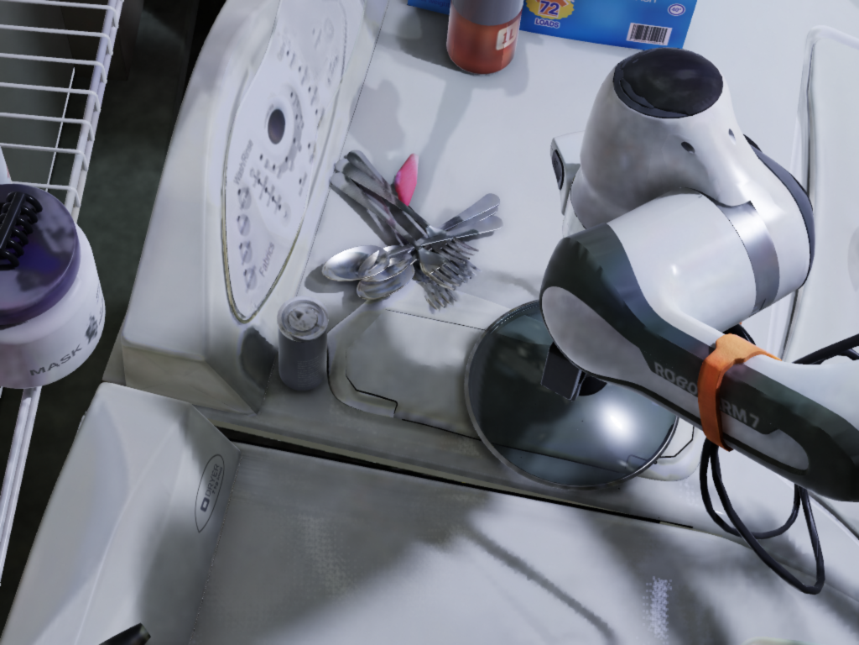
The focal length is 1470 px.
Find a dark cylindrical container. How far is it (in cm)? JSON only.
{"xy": [306, 363], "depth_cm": 123.6}
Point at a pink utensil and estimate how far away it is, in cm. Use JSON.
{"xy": [408, 171], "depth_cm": 139.1}
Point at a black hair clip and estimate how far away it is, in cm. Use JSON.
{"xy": [16, 206], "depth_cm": 86.7}
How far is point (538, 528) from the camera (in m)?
1.229
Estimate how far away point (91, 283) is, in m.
0.897
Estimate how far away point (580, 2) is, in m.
1.447
